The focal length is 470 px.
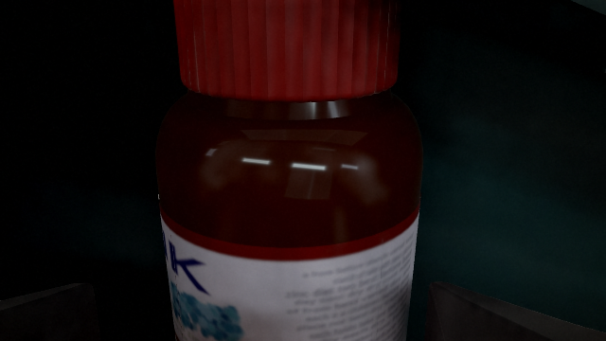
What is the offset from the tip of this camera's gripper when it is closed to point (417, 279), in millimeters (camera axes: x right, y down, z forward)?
(36, 1, 32)

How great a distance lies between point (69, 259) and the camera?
0.12 meters

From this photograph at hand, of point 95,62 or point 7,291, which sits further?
point 7,291

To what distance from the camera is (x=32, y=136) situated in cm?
10.4

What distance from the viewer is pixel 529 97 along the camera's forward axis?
100 mm

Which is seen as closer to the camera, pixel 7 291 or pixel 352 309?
pixel 352 309

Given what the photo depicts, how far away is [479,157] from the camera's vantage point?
105 mm

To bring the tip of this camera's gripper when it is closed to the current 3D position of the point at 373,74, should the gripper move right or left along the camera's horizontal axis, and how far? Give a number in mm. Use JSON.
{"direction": "right", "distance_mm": 17}

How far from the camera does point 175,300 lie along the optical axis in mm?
77

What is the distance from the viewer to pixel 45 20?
0.10 meters

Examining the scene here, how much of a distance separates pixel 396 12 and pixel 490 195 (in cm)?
5.9

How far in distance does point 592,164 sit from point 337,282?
7.4 cm

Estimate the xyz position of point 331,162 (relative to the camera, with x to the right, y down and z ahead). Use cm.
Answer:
(0.4, -0.1, 6.0)

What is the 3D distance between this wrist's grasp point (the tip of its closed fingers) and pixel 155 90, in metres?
0.05

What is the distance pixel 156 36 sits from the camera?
96mm

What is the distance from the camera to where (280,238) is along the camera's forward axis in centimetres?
6.1

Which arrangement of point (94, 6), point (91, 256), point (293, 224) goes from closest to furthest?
point (293, 224)
point (94, 6)
point (91, 256)

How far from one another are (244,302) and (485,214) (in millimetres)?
68

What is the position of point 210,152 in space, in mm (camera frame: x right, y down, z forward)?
(-12, -2, 61)

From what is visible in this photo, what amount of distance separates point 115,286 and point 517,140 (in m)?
0.10

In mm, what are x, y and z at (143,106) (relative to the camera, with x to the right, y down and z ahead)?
(-35, -14, 101)

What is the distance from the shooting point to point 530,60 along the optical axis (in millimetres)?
97

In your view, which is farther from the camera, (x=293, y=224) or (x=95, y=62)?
(x=95, y=62)

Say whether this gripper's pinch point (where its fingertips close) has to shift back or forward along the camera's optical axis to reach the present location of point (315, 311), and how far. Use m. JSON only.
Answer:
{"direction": "back", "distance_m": 0.018}

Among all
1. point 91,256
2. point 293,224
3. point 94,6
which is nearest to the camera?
point 293,224

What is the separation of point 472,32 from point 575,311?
0.08 m
